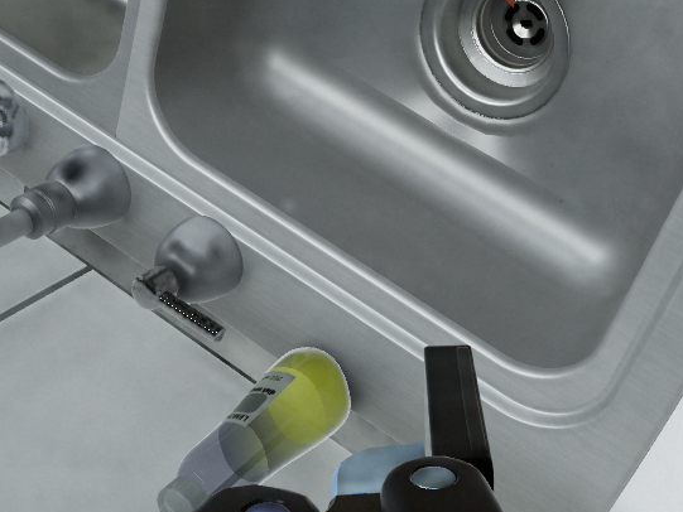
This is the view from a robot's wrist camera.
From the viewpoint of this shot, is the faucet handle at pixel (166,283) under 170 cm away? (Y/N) Y
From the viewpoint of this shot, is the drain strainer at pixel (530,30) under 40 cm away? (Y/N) N
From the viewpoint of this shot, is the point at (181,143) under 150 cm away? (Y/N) Y
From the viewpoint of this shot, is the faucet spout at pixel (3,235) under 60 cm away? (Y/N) N
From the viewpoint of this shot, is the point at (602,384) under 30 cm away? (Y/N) N
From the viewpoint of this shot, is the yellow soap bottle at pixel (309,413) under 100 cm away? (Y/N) Y
